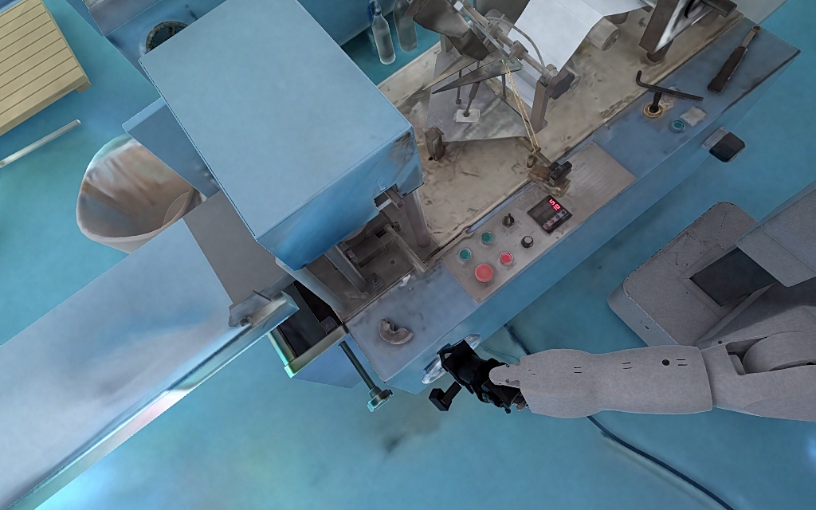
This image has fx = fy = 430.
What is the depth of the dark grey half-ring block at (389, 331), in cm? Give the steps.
Actual size ≈ 7.0 cm
Endpoints: (379, 326), (407, 341)
Size in the image = sqrt((407 - 379)^2 + (341 - 326)^2) = 32 px
Depth = focal length * actual size / size in the image = 430 * 7.0 / 32 = 94.1 cm
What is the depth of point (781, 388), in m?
0.591
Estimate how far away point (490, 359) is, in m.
0.864
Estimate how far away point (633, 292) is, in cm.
142.0
